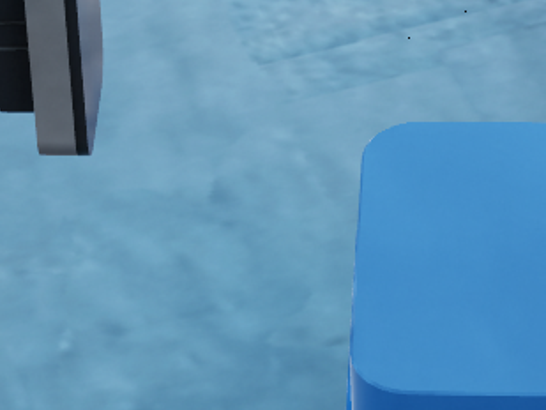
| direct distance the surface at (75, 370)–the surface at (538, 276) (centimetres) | 10.8 |
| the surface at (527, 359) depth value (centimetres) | 59.0 |
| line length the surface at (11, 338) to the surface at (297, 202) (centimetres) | 5.9 |
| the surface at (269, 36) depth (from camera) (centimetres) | 74.9 |
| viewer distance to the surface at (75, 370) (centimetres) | 68.2 |
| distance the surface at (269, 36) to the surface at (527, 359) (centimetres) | 17.2 |
